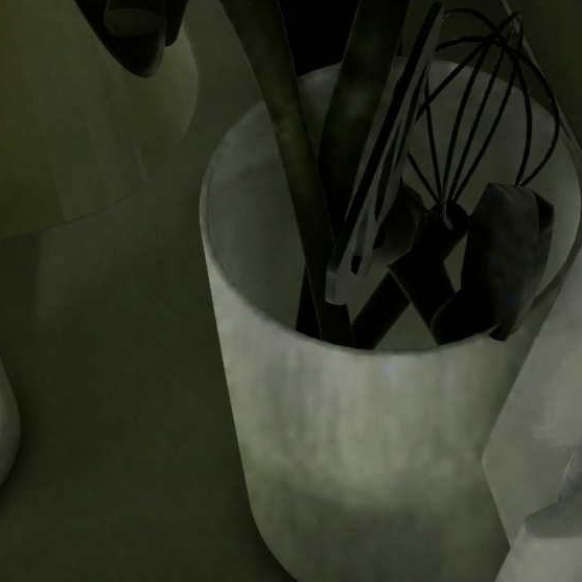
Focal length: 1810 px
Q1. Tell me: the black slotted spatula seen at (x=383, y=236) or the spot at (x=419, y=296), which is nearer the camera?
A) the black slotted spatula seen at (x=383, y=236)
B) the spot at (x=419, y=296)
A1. A)

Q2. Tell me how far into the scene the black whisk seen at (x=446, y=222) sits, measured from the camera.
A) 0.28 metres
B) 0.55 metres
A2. B)

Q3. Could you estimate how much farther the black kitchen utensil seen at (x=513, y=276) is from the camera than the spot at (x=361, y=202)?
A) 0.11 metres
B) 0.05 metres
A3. A)

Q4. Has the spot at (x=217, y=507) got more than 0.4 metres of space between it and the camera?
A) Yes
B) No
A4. A)

